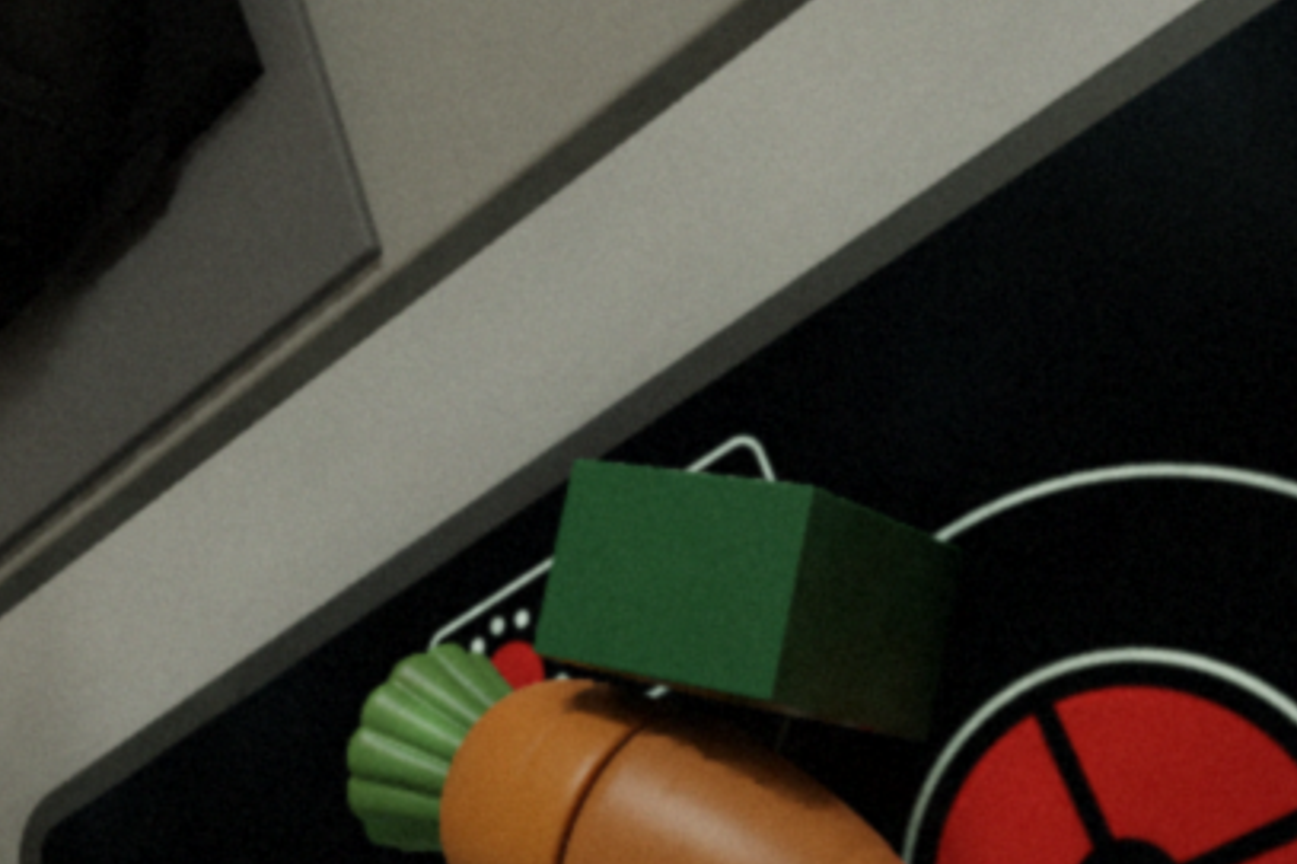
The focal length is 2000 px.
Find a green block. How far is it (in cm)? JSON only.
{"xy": [779, 636], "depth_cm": 23.3}
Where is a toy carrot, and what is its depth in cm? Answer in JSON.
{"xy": [680, 817], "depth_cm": 24.1}
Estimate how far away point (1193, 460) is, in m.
0.246
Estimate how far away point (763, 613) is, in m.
0.235
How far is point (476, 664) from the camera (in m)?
0.285
